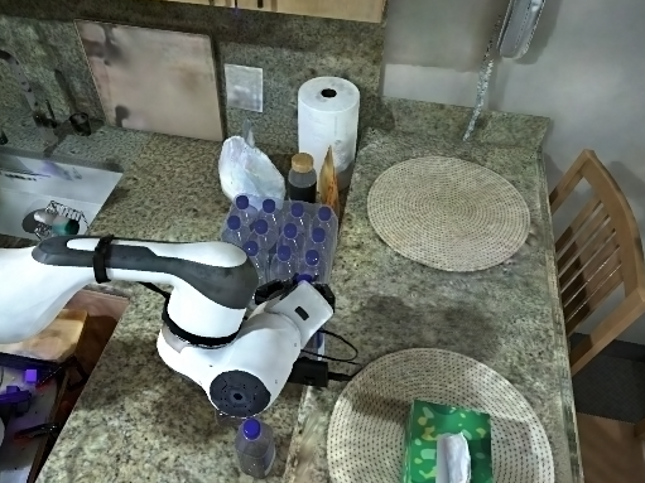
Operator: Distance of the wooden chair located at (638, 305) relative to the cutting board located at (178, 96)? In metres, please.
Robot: 1.27
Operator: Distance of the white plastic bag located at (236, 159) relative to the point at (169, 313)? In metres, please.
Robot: 0.79
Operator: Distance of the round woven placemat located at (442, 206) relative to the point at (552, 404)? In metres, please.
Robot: 0.51
